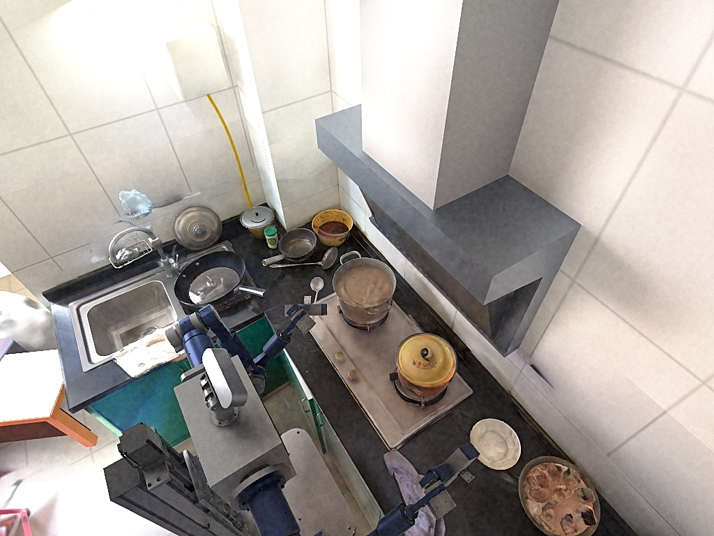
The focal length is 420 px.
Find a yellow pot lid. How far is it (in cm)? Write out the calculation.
Position in the image: (429, 363)
Opposite edges: (405, 340), (446, 381)
Apparent span = sqrt((446 - 405)^2 + (381 - 340)^2) = 58 px
Physical span: about 20.7 cm
Depth = focal length * physical span / apparent span = 420 * 20.7 / 58 = 149.9 cm
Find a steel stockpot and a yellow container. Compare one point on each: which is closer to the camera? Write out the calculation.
Steel stockpot: at (365, 278), depth: about 176.2 cm
Yellow container: at (330, 229), depth: about 215.5 cm
Comparison: 176.2 < 215.5
Closer: steel stockpot
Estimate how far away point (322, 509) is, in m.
1.71
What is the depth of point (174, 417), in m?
2.02
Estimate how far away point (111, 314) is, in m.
2.00
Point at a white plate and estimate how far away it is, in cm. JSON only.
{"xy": [499, 451], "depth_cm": 144.7}
